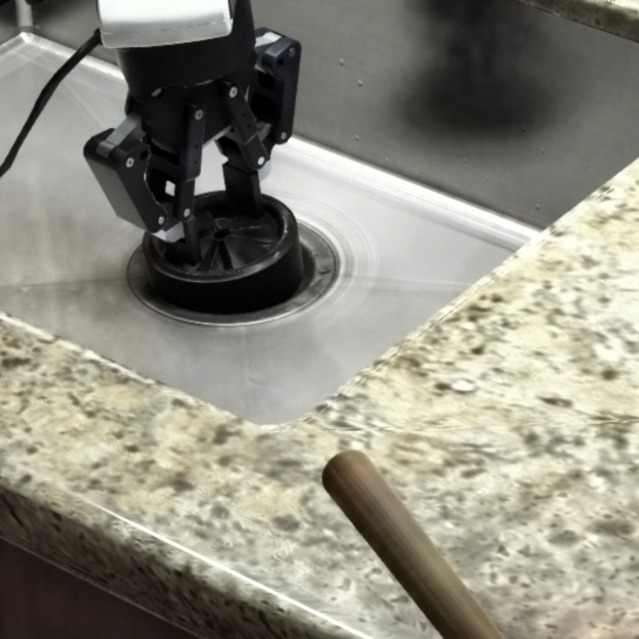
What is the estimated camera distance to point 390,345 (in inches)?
64.58

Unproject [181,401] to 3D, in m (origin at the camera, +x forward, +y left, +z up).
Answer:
(1.329, 0.058, -0.034)

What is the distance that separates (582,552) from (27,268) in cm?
56.0

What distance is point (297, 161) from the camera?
1.788m

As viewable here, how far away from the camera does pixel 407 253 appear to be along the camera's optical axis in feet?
5.619

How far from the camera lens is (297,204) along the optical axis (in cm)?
176.0

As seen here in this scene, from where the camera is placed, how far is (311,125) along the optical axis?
179.2 centimetres

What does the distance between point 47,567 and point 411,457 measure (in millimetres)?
172

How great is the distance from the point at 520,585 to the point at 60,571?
22.6cm

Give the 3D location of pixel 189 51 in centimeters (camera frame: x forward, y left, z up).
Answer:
(158.7, 6.5, 13.5)

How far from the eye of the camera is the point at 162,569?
1.245m

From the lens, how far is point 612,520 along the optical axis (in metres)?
1.251

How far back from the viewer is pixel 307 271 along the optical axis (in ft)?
5.676

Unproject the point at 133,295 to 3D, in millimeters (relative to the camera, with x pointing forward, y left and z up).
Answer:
(1693, 100, 13)

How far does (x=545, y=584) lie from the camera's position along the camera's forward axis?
4.000 ft
